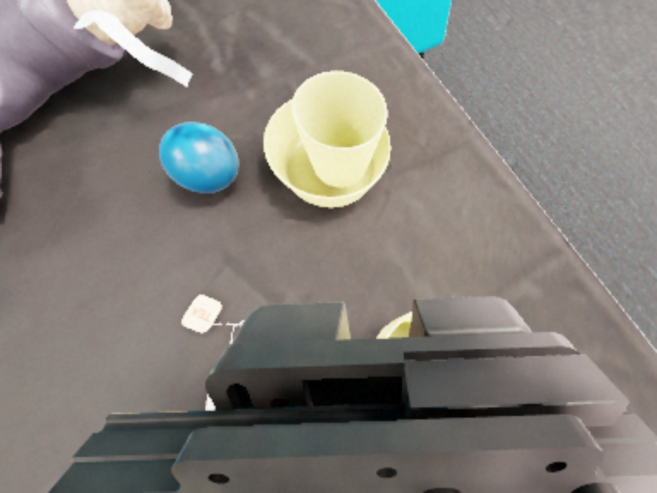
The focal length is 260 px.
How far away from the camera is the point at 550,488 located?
2.8 centimetres

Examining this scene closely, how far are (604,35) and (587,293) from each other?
177.4 cm

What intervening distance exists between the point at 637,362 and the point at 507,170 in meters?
0.249

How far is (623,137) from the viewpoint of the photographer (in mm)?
904

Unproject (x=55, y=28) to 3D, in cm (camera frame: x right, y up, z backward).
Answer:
(-21.2, 17.5, -24.8)

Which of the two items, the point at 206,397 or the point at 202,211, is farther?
the point at 202,211

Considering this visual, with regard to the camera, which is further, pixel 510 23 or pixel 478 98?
pixel 510 23

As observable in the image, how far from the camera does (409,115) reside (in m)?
0.307

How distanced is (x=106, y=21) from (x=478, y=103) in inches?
46.19

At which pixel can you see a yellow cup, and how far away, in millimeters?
(351, 105), 240 millimeters

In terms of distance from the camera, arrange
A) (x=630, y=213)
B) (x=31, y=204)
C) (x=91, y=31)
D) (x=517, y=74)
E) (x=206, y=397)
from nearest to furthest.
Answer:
(x=206, y=397)
(x=91, y=31)
(x=31, y=204)
(x=630, y=213)
(x=517, y=74)

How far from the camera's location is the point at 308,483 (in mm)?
32

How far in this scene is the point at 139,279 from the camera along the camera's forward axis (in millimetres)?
270

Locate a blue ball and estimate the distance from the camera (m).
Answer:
(206, 166), 0.240 m

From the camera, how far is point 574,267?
246mm

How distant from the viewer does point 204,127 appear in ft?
0.802

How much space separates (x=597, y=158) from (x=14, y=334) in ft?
5.193

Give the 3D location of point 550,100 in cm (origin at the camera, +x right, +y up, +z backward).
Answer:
(98.5, 64.3, -96.8)

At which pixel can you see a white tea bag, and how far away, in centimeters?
(207, 308), 25.6 centimeters

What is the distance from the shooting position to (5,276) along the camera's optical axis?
0.910 feet
